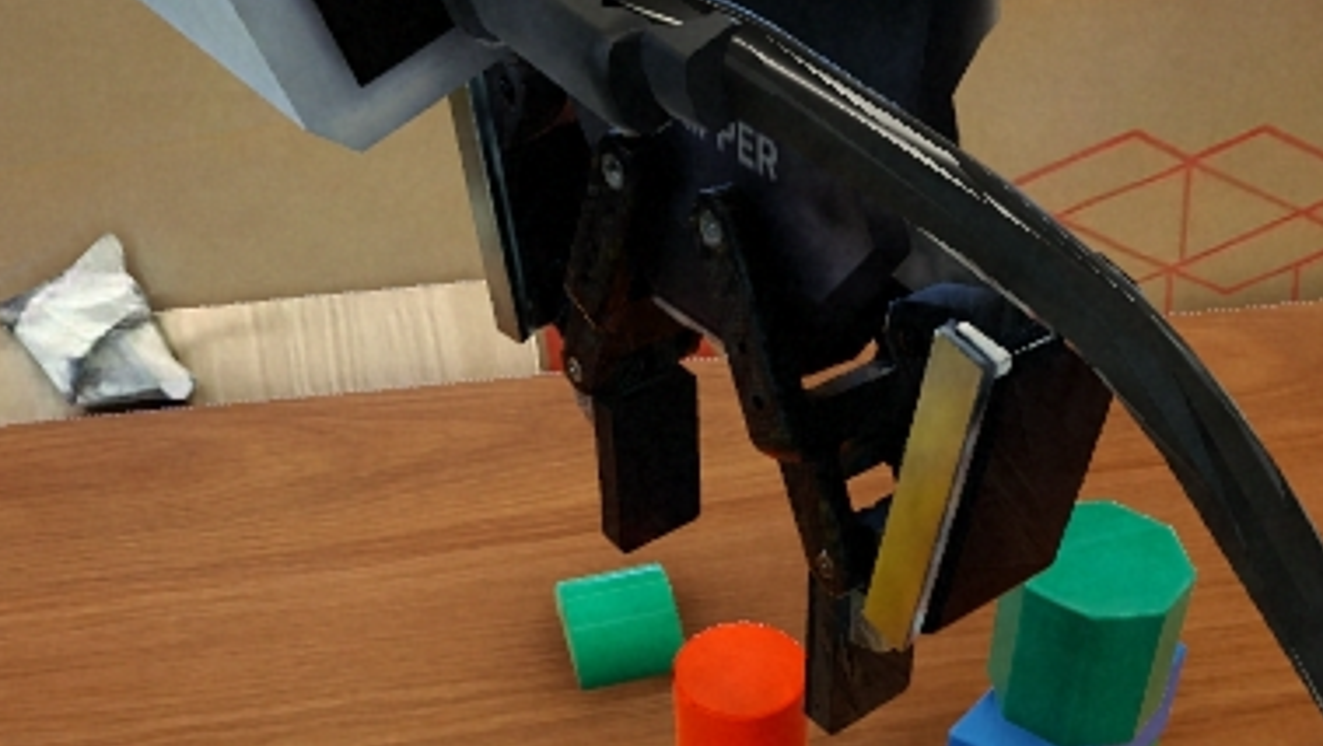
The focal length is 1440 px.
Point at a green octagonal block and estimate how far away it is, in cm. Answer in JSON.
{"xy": [1076, 642], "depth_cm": 29.7}
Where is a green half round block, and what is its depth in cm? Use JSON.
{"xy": [638, 600], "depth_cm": 39.2}
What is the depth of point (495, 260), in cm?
27.8
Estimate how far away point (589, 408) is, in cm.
29.4
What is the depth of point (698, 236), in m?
0.217
